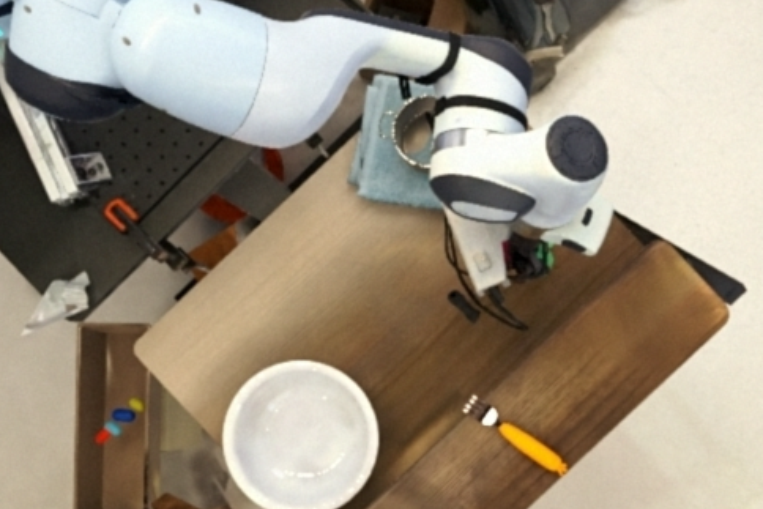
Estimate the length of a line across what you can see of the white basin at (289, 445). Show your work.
Actual size ≈ 21.0 cm
Edge pixels: (222, 438), (378, 438)
Apparent size = 378 − 222 = 156 px
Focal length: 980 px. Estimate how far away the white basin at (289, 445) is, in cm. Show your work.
Depth = focal length × actual size / apparent size = 980 × 21.0 / 156 = 131.9 cm
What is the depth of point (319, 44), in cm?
87.6
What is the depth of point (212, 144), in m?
1.348
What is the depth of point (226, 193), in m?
1.649
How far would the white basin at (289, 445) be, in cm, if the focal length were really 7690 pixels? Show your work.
Depth = focal length × actual size / apparent size = 7690 × 21.0 / 156 = 1035.2 cm
